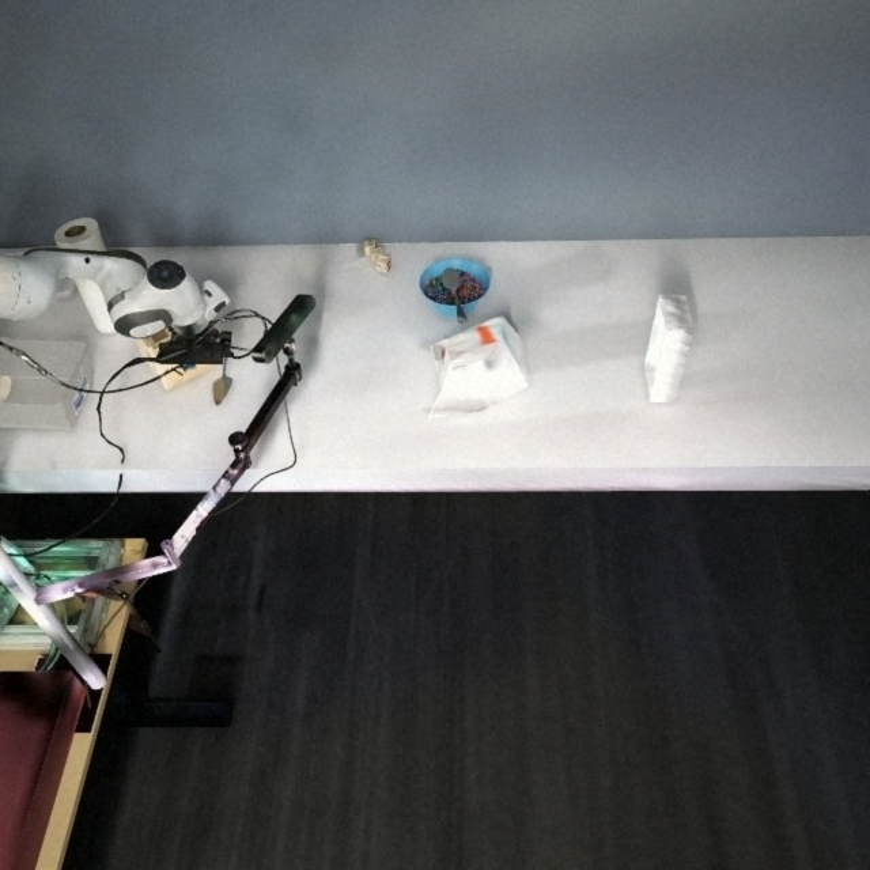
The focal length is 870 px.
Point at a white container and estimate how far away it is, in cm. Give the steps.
Position in the image: (658, 377)
Opposite edges: (656, 402), (680, 293)
Span in the image = √((680 - 656)² + (402 - 293)²) = 112 px
True span ≈ 25.1 cm
Depth = focal length × true span / span in the image = 870 × 25.1 / 112 = 195.0 cm
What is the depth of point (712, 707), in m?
2.595
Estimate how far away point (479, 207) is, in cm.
225.4
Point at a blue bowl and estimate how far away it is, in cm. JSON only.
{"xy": [480, 276], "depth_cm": 218.3}
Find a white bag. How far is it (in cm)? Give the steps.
Position in the image: (464, 374)
Opposite edges: (454, 334), (488, 407)
Span in the image = √((488 - 454)² + (407 - 334)²) = 81 px
True span ≈ 19.3 cm
Depth = focal length × true span / span in the image = 870 × 19.3 / 81 = 207.3 cm
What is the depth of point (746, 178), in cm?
217.1
